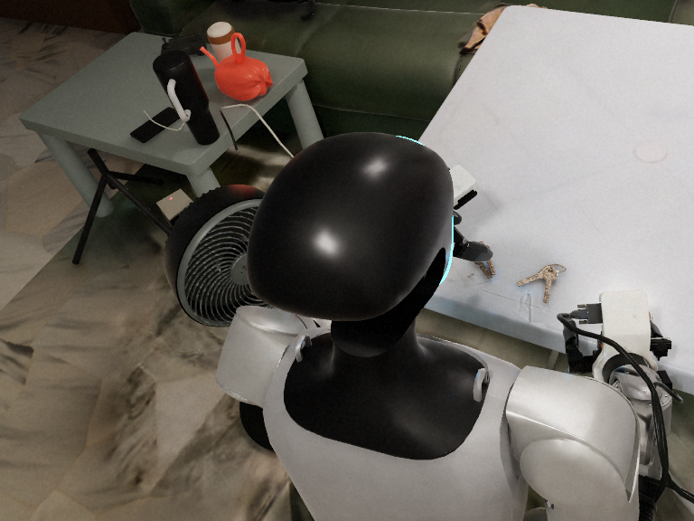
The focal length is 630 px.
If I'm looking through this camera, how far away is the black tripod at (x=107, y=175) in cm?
211 cm

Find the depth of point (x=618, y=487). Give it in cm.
42 cm

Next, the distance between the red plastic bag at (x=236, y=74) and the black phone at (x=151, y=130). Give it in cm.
31 cm

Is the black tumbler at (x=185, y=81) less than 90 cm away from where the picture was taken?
No

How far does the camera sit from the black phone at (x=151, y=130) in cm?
189 cm

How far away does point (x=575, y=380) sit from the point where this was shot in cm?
46 cm

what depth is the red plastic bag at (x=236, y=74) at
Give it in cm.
184 cm

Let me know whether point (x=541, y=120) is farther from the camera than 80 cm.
Yes

